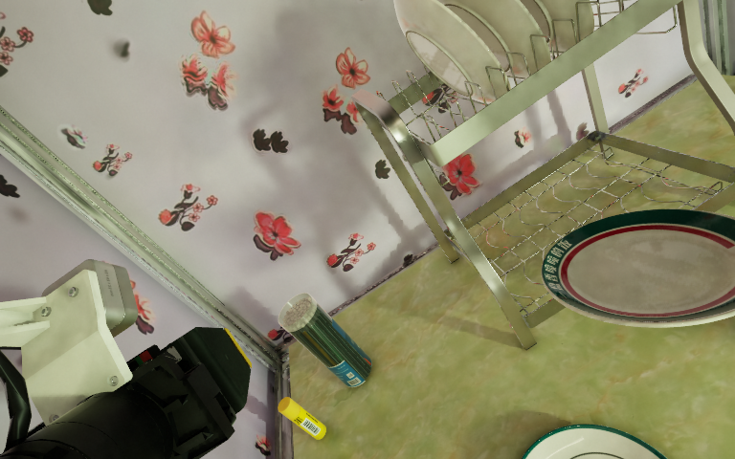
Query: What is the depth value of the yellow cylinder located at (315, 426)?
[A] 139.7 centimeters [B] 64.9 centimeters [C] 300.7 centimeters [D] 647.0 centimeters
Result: [B]
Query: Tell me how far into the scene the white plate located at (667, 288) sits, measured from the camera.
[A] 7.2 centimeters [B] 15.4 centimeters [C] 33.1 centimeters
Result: [C]
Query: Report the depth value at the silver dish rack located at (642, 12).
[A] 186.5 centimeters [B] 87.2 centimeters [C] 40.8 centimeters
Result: [C]
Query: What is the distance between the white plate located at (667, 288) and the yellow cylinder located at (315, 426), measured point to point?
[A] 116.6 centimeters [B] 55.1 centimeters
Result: [B]
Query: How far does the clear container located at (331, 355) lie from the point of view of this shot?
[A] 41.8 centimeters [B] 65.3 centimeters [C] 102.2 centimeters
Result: [B]
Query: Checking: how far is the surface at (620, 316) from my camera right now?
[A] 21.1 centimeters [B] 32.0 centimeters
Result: [B]
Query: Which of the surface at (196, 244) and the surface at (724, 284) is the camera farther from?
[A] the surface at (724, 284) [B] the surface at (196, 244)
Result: [B]
